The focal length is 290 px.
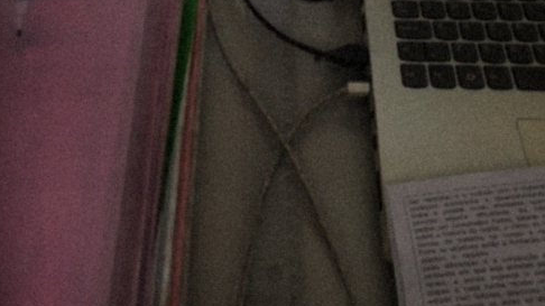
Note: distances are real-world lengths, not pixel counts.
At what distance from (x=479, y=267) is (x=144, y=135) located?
185 mm

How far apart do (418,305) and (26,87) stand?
0.725ft

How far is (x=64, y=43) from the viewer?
15.4cm

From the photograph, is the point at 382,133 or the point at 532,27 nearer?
the point at 382,133

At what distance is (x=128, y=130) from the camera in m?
0.13

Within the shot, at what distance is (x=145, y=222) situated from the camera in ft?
0.47

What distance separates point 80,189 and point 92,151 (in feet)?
0.06

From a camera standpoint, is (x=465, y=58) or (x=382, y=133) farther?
(x=465, y=58)

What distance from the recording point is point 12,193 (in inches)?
4.88

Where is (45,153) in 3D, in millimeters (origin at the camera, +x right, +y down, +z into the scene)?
(-100, 1, 131)

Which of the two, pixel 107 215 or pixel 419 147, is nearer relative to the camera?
pixel 107 215

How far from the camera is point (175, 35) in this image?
0.635ft

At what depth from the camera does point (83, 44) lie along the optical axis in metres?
0.15

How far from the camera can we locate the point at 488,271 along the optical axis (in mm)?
148

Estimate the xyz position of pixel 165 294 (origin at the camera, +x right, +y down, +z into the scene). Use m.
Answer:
(-0.056, 0.074, 0.149)

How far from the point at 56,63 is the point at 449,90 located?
231mm

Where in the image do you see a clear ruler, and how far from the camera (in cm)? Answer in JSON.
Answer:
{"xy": [283, 269], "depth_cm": 16.8}

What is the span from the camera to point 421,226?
0.520 ft
